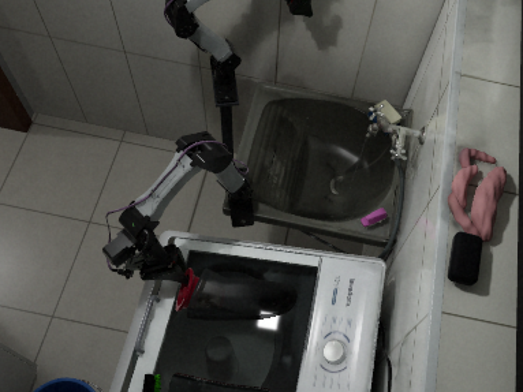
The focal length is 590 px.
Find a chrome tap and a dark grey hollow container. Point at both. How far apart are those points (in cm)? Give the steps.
Chrome tap: at (383, 126), depth ≈ 168.5 cm
Dark grey hollow container: at (265, 301), depth ≈ 149.0 cm
Gap in the image plane ≈ 56.9 cm
Depth gap = 168.5 - 149.0 = 19.5 cm
Straight-line distance = sqrt(gap in the image plane^2 + depth gap^2) = sqrt(56.9^2 + 19.5^2) = 60.1 cm
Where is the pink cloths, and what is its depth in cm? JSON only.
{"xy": [492, 183], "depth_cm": 128.8}
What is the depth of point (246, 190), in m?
1.69
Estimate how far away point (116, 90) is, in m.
2.63
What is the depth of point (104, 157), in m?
2.85
